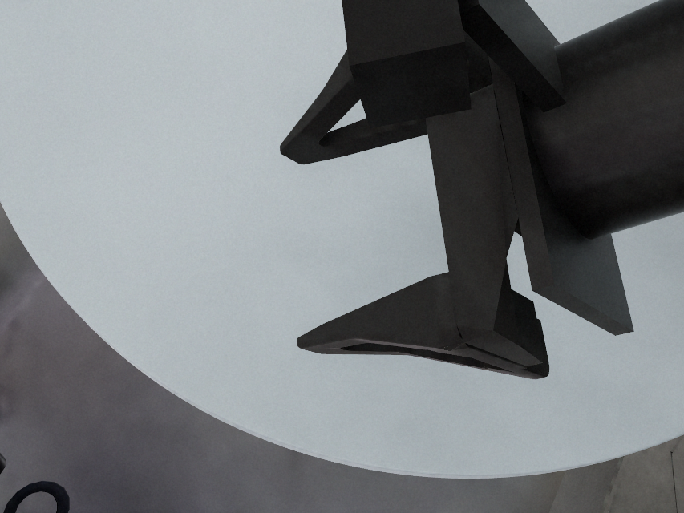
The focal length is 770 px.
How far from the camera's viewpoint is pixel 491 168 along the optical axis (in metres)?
0.209

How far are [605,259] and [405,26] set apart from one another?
12.0cm

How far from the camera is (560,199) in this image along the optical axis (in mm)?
210

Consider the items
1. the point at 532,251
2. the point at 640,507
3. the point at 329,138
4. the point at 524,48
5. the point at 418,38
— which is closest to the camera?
the point at 418,38

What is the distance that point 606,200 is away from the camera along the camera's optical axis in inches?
8.14

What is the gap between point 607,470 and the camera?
0.762m

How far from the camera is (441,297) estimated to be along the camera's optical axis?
0.674ft

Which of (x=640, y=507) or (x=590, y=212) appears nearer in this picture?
(x=590, y=212)

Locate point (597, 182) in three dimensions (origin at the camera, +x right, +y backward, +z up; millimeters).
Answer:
(67, -204, 19)

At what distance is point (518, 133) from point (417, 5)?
0.218 feet

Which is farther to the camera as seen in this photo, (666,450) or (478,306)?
(666,450)

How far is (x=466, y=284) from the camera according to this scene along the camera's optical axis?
8.02 inches

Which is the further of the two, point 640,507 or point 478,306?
point 640,507

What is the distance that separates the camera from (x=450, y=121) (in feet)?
0.717

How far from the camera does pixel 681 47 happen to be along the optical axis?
0.618 feet

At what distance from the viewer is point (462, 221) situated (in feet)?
0.688

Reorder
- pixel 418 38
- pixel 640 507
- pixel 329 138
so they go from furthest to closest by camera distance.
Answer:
pixel 640 507 > pixel 329 138 > pixel 418 38

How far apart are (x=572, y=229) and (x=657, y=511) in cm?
61.1

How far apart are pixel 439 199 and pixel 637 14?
70mm

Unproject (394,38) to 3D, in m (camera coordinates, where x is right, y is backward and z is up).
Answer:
(0.010, -0.147, 0.042)

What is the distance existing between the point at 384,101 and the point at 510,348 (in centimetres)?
8.5

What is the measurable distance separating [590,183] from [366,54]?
0.086 m

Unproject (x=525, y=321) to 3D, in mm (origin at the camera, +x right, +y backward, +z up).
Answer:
(54, -229, -19)
